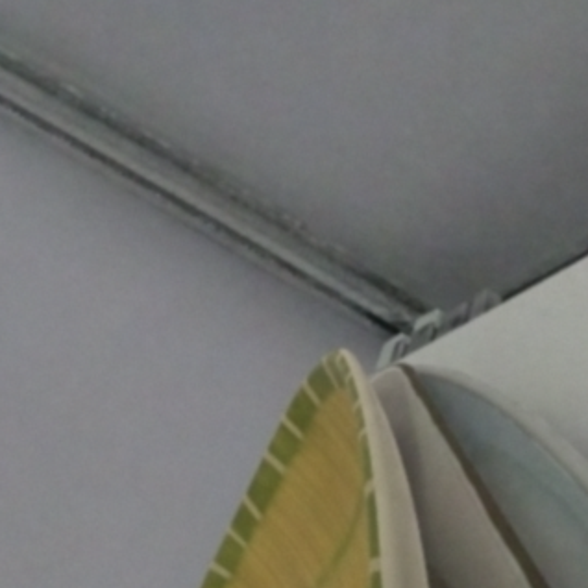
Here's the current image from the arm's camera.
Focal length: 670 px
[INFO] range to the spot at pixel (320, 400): 20.7 cm
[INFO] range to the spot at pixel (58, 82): 36.5 cm
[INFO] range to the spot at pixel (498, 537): 12.0 cm
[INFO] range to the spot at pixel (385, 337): 42.3 cm
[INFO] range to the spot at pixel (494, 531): 12.2 cm
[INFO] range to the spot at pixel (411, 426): 20.9 cm
